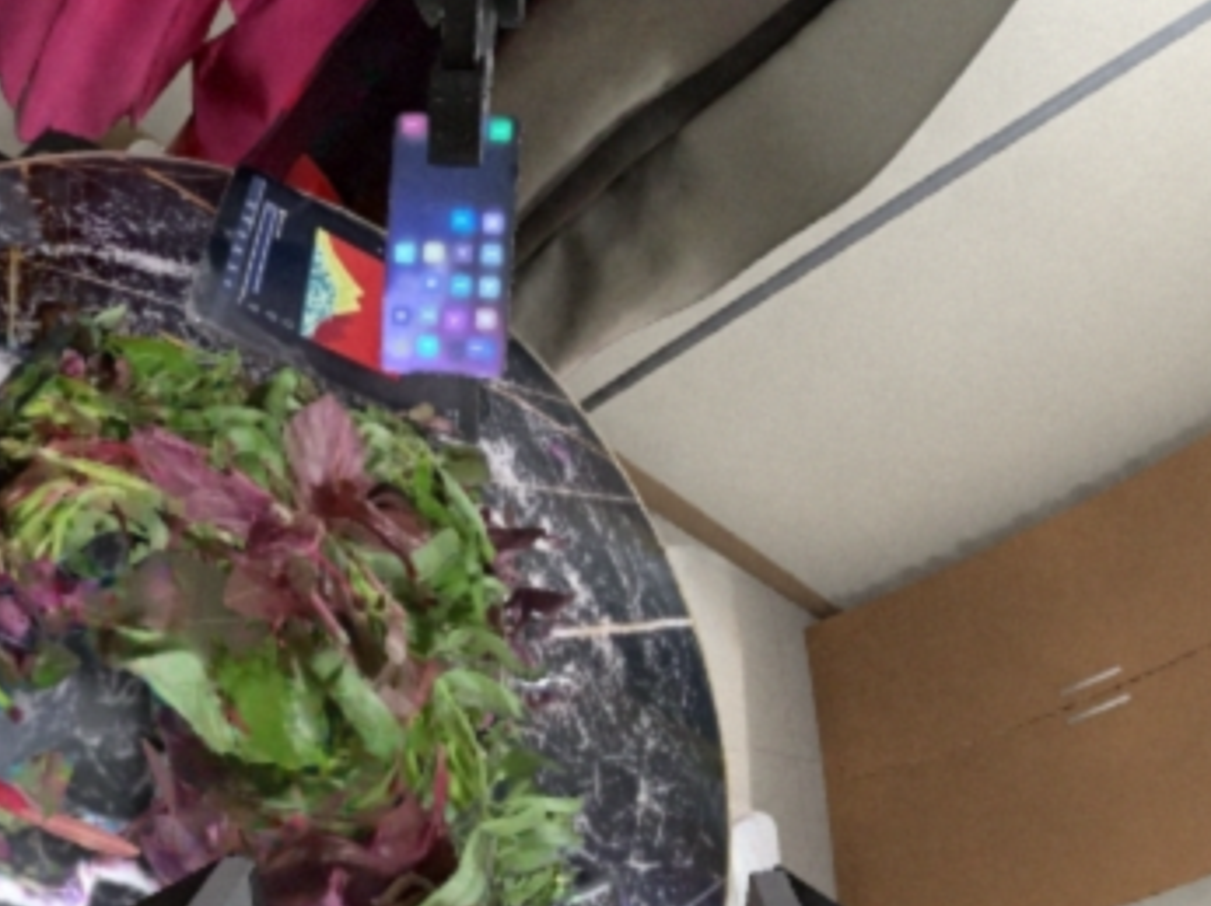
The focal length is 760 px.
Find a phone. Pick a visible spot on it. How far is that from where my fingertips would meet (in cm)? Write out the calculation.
Where the fingertips would meet: at (504, 888), depth ≈ 13.3 cm
Phone: at (449, 218), depth ≈ 37.4 cm
Forward = object depth - fingertip depth = 37.4 - 13.3 = 24.1 cm
Right of the fingertips ≈ -4.4 cm
Down from the fingertips ≈ -20.6 cm
Straight-line distance = sqrt(forward^2 + right^2 + down^2) = sqrt(24.1^2 + (-4.4)^2 + (-20.6)^2) = 32.0 cm
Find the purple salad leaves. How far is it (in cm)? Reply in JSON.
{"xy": [232, 498], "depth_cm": 35.2}
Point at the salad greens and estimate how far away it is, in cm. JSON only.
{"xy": [215, 414], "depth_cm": 36.3}
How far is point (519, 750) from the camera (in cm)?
36.9
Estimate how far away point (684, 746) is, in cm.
60.6
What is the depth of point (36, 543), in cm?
28.0
